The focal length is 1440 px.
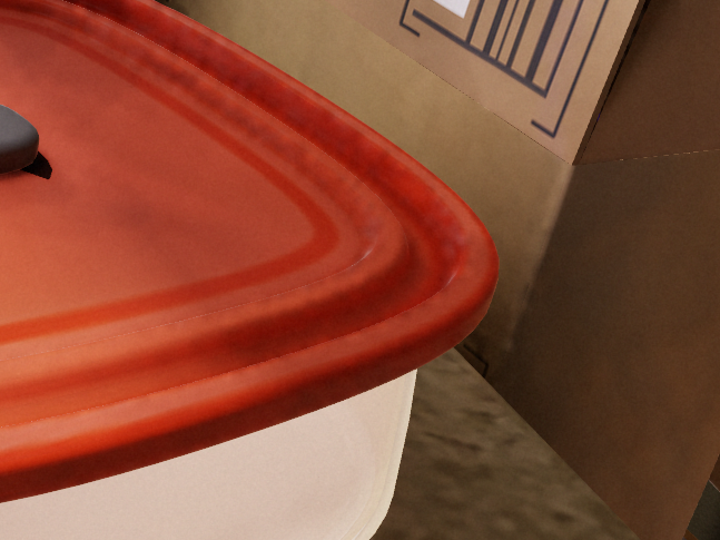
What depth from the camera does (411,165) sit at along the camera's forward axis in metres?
0.267

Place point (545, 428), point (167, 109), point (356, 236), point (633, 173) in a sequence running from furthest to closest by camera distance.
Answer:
point (545, 428)
point (633, 173)
point (167, 109)
point (356, 236)

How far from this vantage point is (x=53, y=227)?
219 mm

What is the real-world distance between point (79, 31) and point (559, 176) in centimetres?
17.4

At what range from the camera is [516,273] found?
0.440 metres

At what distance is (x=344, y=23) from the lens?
489 mm

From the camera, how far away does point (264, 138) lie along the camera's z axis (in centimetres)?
26.9

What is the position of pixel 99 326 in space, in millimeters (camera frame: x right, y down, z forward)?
(-36, 8, 198)

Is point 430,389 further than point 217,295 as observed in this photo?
Yes

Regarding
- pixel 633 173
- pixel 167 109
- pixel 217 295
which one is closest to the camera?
pixel 217 295

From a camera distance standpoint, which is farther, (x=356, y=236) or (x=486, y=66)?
(x=486, y=66)

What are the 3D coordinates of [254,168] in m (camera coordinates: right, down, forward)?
(-0.019, -0.018, 0.257)

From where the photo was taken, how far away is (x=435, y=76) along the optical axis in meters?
0.457

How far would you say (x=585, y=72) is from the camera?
1.350 feet

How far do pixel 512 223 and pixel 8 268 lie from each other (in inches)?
9.96

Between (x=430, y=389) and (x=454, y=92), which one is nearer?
(x=430, y=389)

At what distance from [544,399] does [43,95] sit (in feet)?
0.839

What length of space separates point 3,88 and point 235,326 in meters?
0.084

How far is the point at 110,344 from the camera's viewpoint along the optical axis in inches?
7.49

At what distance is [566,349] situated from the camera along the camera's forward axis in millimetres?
468

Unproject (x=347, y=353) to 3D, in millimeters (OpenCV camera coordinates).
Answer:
(-2, 12, 201)
